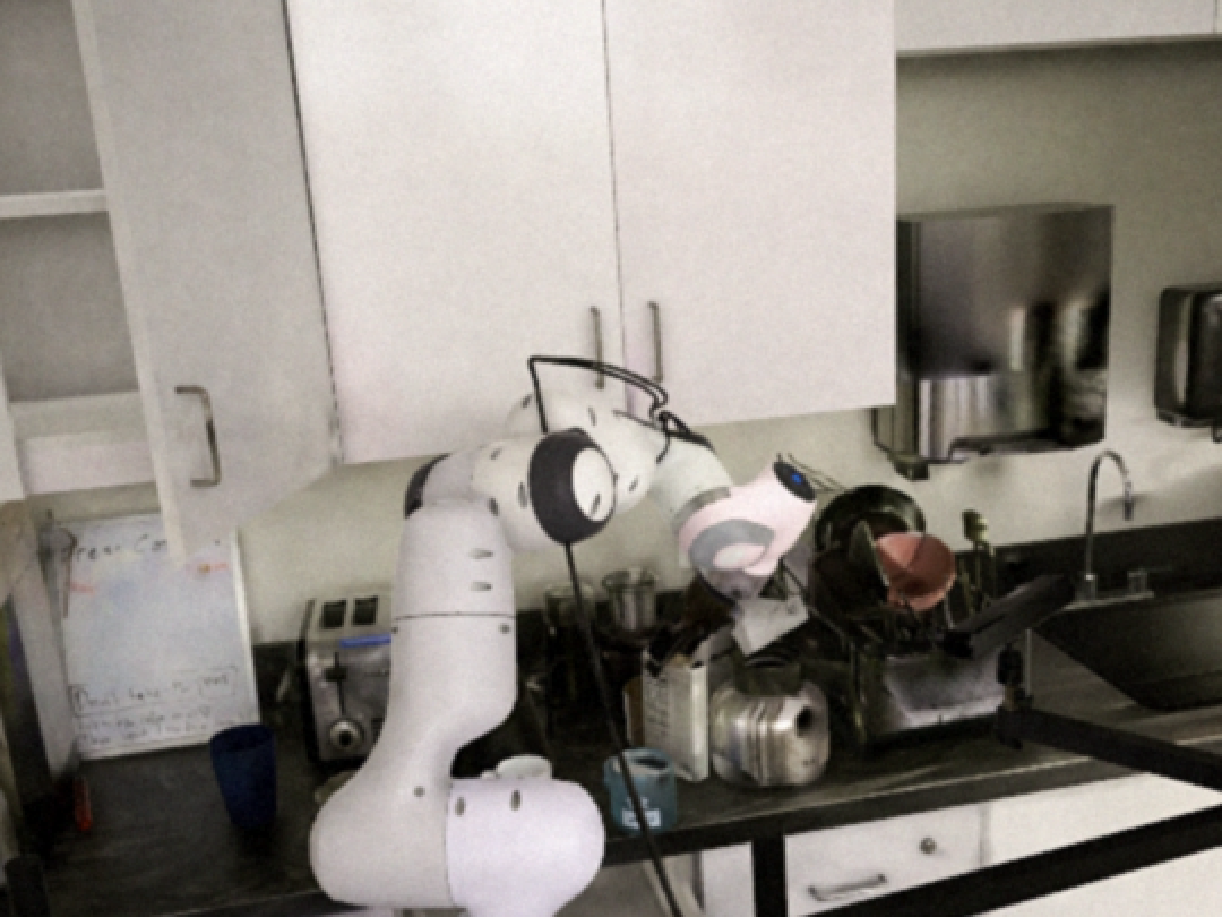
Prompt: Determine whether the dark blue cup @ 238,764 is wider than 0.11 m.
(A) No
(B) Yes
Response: A

